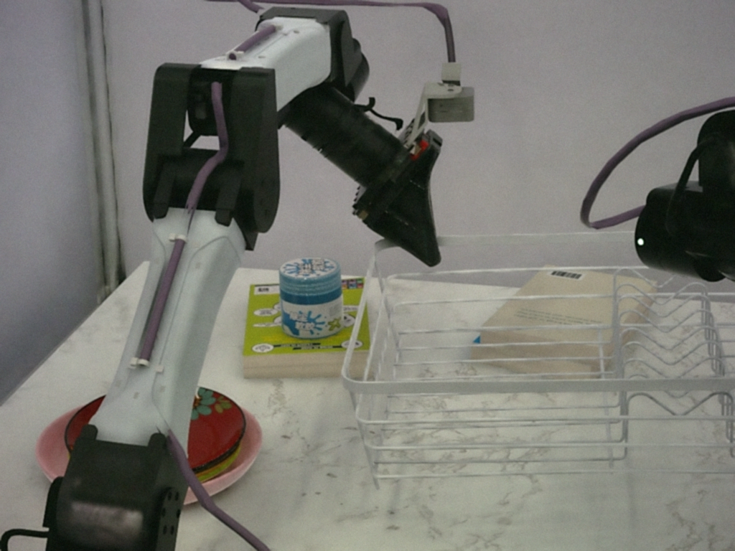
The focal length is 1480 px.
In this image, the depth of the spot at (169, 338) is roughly 1.07 m.
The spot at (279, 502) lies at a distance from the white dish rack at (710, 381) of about 0.39 m.
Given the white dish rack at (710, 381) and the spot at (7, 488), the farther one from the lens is the spot at (7, 488).
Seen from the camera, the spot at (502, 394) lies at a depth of 1.47 m.
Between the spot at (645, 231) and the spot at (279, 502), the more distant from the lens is the spot at (279, 502).
